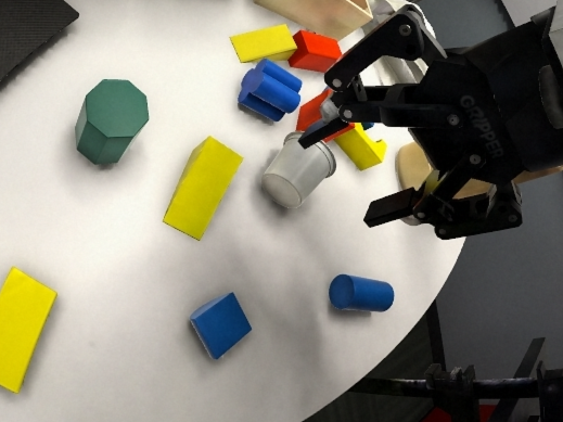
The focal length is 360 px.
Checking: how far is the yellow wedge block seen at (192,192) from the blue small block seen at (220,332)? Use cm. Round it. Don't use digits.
Nine centimetres

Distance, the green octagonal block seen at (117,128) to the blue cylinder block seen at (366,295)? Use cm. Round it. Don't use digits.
Twenty-three centimetres

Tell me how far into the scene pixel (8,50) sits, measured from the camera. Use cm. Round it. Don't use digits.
Sixteen centimetres

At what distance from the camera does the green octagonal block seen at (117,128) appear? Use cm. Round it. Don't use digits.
Eighteen centimetres

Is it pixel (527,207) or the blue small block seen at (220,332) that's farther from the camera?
Pixel (527,207)

